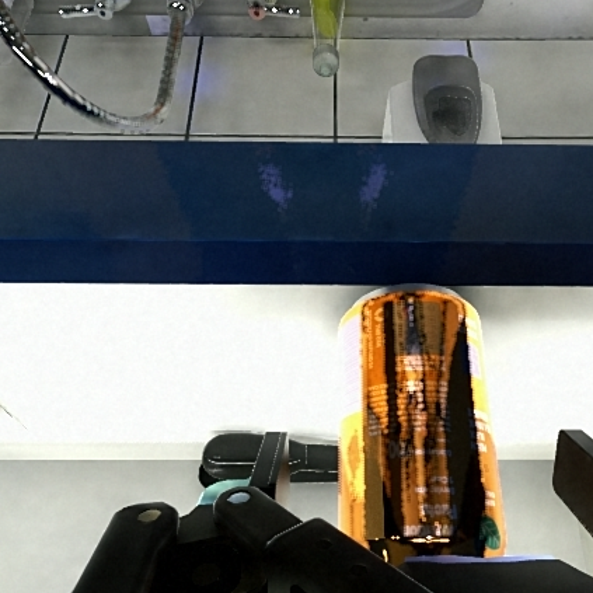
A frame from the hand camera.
[request] Starting from the current fingertip position, how should the arm move in the gripper frame to reach point (380, 300)? (in millimetres) Use signs: + is right and up and forward.
[reply] -11, 45, 24
[request] Looking at the gripper, is point (62, 288) off to its left or its right?
[reply] left
[request] how far up or down should you move the gripper, in its own frame, to line up on point (62, 288)? (in millimetres) Use signs: + is up.
[reply] 48
[request] If the hand keeps moving straight where it points, how far until the fingertips are level with point (62, 288)? (in millimetres)
[reply] 37
